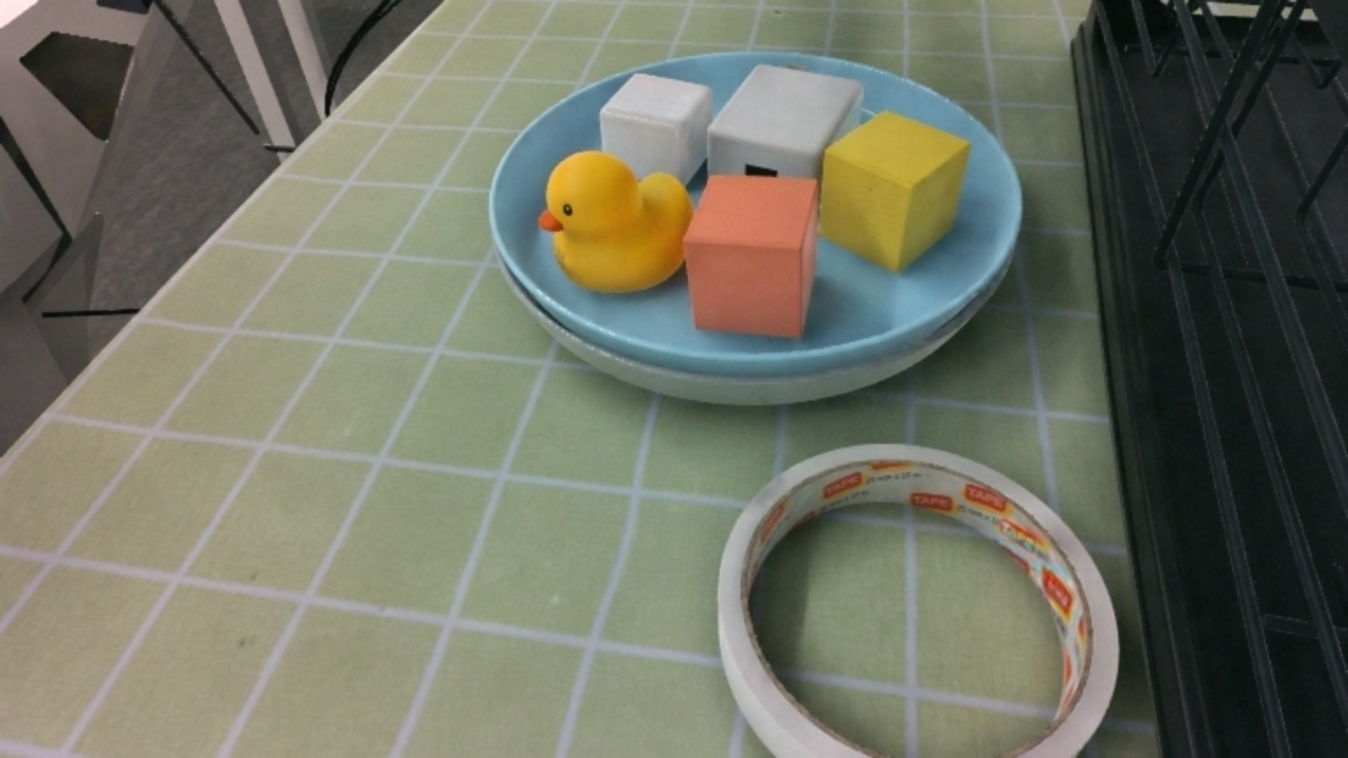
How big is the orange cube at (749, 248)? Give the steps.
True size ≈ 4.9 cm
Edges: (745, 333), (753, 175)
Size in pixels = √((753 − 745)² + (333 − 175)²) = 158 px
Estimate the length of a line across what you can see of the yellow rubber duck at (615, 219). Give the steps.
True size ≈ 4.1 cm
Edges: (599, 291), (628, 168)
Size in pixels = √((628 − 599)² + (291 − 168)²) = 126 px
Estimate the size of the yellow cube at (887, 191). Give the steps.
True size ≈ 4.8 cm
Edges: (863, 257), (914, 121)
Size in pixels = √((914 − 863)² + (257 − 121)²) = 145 px
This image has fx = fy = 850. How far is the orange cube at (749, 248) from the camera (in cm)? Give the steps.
Depth = focal length × true size / size in pixels = 850 × 4.9 / 158 = 26.4 cm
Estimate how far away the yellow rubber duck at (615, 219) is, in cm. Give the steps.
Depth = focal length × true size / size in pixels = 850 × 4.1 / 126 = 27.7 cm
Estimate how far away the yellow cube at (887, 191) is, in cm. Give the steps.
Depth = focal length × true size / size in pixels = 850 × 4.8 / 145 = 28.1 cm
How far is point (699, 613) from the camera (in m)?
0.22
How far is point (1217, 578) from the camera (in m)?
0.21
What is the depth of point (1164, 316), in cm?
26.9
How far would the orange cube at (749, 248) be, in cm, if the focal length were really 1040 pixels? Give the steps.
Depth = focal length × true size / size in pixels = 1040 × 4.9 / 158 = 32.3 cm
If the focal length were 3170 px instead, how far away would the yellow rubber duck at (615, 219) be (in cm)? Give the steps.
Depth = focal length × true size / size in pixels = 3170 × 4.1 / 126 = 103.2 cm
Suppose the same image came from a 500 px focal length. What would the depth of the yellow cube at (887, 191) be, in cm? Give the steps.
Depth = focal length × true size / size in pixels = 500 × 4.8 / 145 = 16.6 cm
